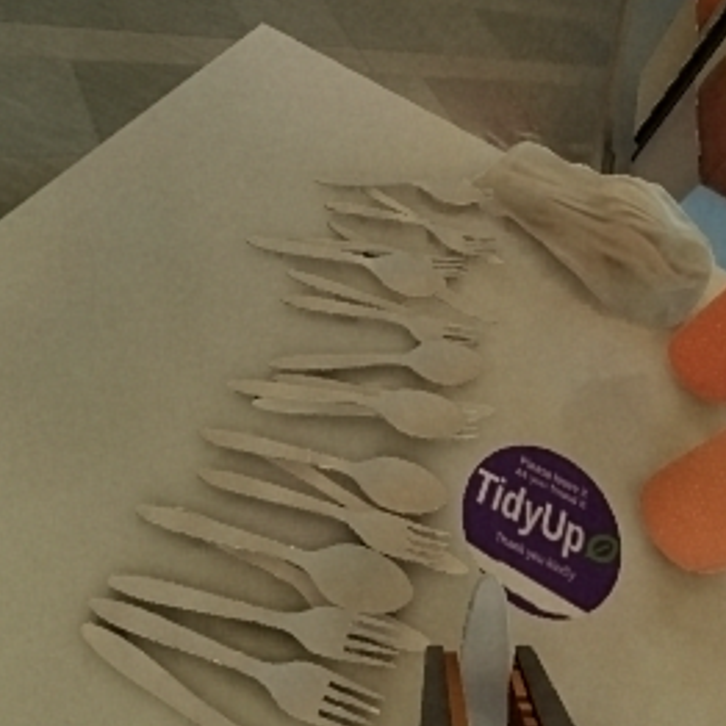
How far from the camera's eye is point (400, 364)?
0.353 metres

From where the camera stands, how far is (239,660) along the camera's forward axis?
0.761ft

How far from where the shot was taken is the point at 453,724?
0.263ft

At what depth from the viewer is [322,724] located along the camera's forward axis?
228 millimetres

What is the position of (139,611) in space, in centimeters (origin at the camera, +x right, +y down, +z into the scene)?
(-9.9, 12.4, 24.3)

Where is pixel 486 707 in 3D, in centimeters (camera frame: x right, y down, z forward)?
(2.8, 7.3, 9.5)

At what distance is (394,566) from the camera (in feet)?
0.896

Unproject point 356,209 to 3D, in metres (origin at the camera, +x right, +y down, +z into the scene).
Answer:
(0.008, -0.114, 0.444)

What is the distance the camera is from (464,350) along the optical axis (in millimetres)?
376

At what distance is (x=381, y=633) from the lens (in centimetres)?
25.8

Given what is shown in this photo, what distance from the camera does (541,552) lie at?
0.997 ft

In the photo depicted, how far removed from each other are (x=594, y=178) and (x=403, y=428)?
1.067 ft

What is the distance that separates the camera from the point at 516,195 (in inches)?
19.00
